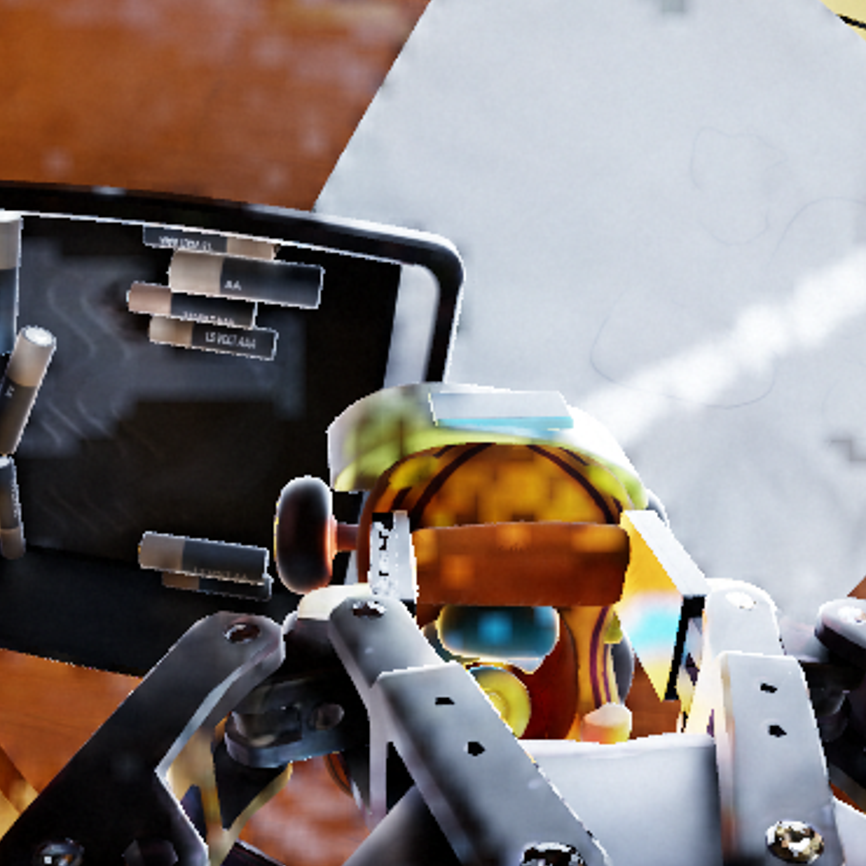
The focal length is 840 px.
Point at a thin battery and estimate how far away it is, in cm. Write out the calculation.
Position in the image: (214, 340)
Endpoints: (147, 327), (275, 345)
Size in pixels = sqrt((275 - 147)^2 + (345 - 327)^2) = 129 px
Actual size: about 4.3 cm
Distance = focal length * actual size / size in pixels = 840 * 4.3 / 129 = 28.0 cm
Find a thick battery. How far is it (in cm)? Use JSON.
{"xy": [24, 352], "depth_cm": 26.9}
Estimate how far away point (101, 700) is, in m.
0.380
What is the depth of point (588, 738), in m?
0.189
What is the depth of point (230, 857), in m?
0.404
